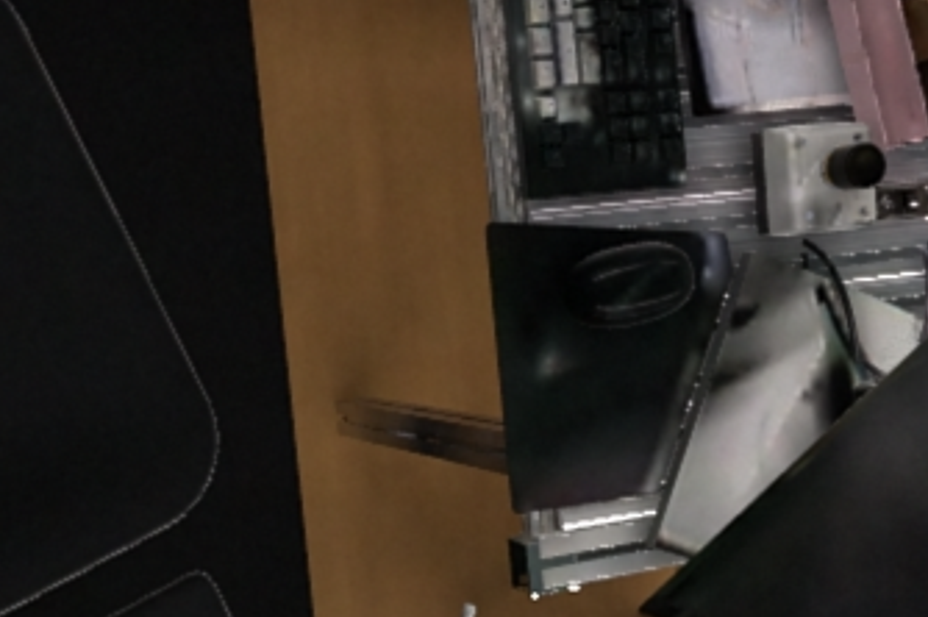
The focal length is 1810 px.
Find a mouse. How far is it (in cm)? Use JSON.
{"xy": [618, 282], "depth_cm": 133.3}
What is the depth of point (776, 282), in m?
1.409
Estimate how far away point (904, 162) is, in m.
1.475
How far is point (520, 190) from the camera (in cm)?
133.8
